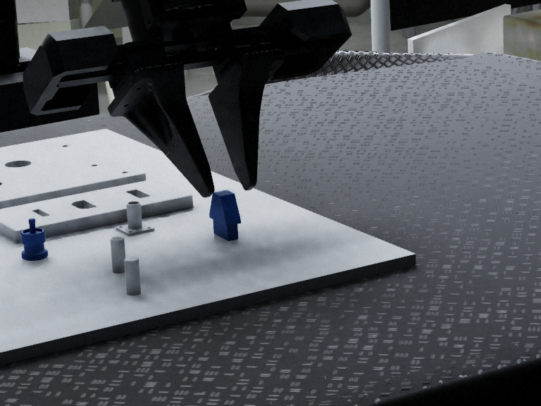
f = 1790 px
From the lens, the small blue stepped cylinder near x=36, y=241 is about 99.6 centimetres away.
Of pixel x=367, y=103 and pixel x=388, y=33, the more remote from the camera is pixel x=388, y=33.
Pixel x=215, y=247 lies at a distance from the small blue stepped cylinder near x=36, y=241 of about 10.0 centimetres.
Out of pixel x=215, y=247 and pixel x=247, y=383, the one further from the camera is pixel x=215, y=247.
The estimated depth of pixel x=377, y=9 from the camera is 238.3 centimetres.
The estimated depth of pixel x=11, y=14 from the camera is 153.6 centimetres.
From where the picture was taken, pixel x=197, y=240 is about 102.2 centimetres away.
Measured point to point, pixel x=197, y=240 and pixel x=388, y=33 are 141.1 centimetres apart.
